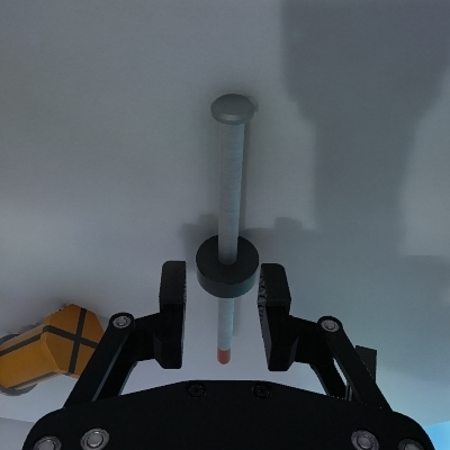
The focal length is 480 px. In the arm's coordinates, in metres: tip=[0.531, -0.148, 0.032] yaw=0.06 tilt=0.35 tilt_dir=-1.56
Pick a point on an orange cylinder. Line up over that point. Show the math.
Orange cylinder: at (61, 349)
Spot straight below the gripper: (223, 217)
Offset right in the picture ≈ -0.085 m
Offset up in the picture ≈ -0.107 m
Picture right, in the arm's axes = (cos(yaw), sin(yaw)) = (cos(0.06), sin(0.06)) = (0.998, 0.060)
Picture up, in the arm's axes = (-sin(yaw), cos(yaw)) = (-0.060, 0.998)
Move = offset right · picture right + offset up · picture up = -0.085 · (0.998, 0.060) + (-0.107) · (-0.060, 0.998) = (-0.078, -0.112) m
New position = tip + move = (0.531, -0.148) + (-0.078, -0.112) = (0.453, -0.260) m
Distance to move = √((-0.078)² + (-0.112)²) = 0.136 m
Lined up to begin with (within 0.02 m)? 0.136 ≥ 0.02, so no
